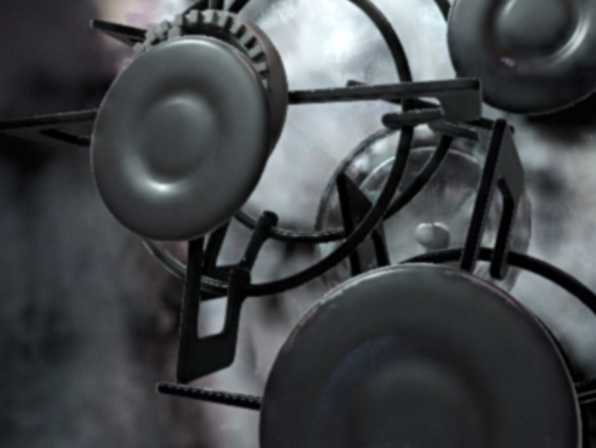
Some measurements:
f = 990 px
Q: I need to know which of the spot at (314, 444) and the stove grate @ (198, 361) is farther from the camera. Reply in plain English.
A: Comparing the spot at (314, 444) with the stove grate @ (198, 361), the object at greater depth is the stove grate @ (198, 361).
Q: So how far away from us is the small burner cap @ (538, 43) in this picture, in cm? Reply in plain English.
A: From where the picture was taken, the small burner cap @ (538, 43) is about 38.5 cm away.
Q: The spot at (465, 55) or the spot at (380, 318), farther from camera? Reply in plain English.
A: Looking at the spot at (465, 55) and the spot at (380, 318), the one further back is the spot at (465, 55).
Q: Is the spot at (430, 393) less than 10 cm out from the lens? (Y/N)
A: N
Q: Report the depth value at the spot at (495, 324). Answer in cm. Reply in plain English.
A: From the viewpoint of this photo, the spot at (495, 324) is 28.4 cm away.
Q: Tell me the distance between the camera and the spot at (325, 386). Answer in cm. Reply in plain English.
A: Along the camera's viewing axis, the spot at (325, 386) is 30.5 cm out.
